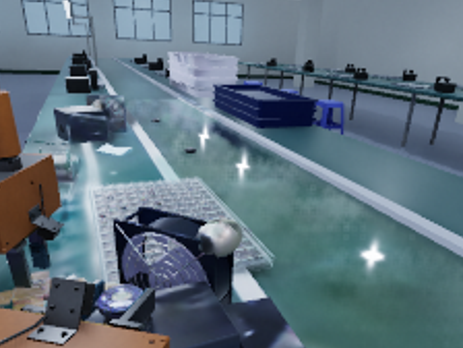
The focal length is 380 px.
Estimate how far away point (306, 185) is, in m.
1.177
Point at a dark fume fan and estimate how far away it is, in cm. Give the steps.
Position in the image: (170, 272)
Edge pixels: (115, 243), (233, 262)
Apparent size = sqrt((233 - 115)^2 + (262 - 243)^2) = 120 px
True size: about 16.0 cm
Depth = focal length * true size / apparent size = 380 * 16.0 / 120 = 50.7 cm
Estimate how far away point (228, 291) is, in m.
0.526
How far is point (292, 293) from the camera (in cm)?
65.5
